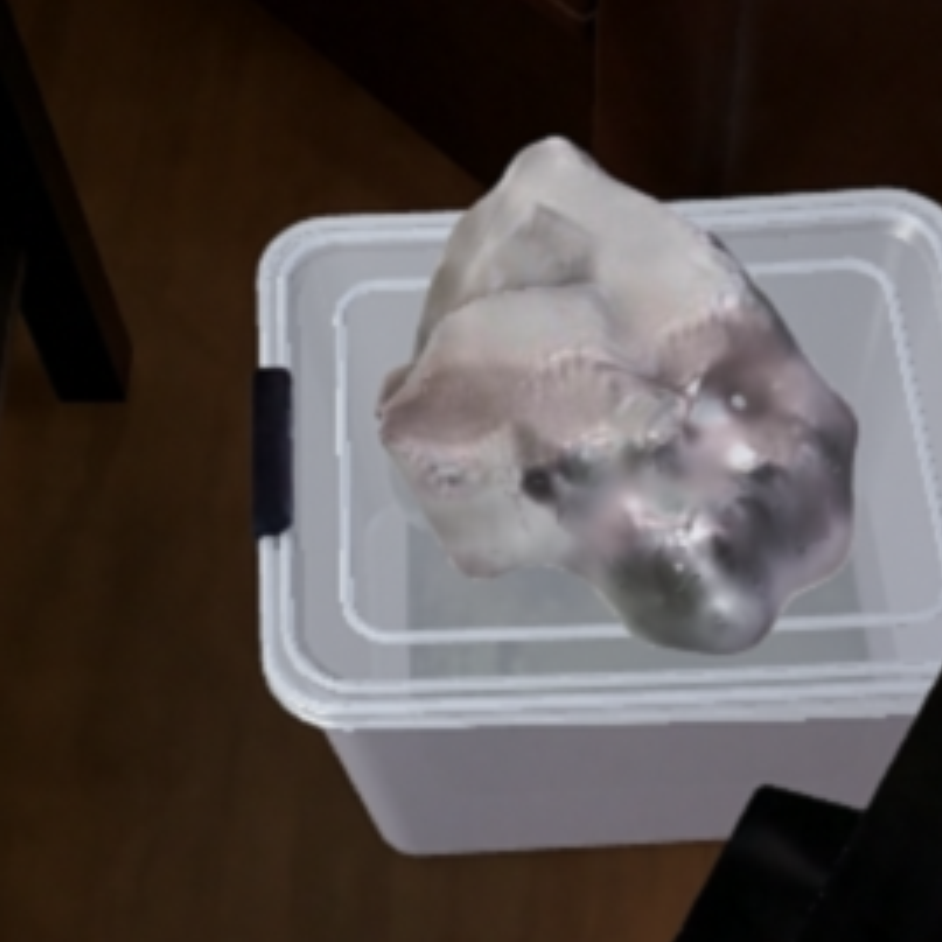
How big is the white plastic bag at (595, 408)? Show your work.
Physical span ≈ 28.4 cm
Opposite edges: (423, 298), (843, 567)
Span in pixels = √((843 − 423)² + (567 − 298)²) = 499 px
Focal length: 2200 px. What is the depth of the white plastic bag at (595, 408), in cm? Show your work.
Distance = focal length × physical span ÷ span in pixels = 2200 × 28.4 ÷ 499 = 125.2 cm
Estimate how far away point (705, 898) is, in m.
1.115
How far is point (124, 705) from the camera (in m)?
1.522
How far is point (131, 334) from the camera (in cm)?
167.9
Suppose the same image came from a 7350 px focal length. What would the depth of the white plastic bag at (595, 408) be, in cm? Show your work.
Distance = focal length × physical span ÷ span in pixels = 7350 × 28.4 ÷ 499 = 418.3 cm
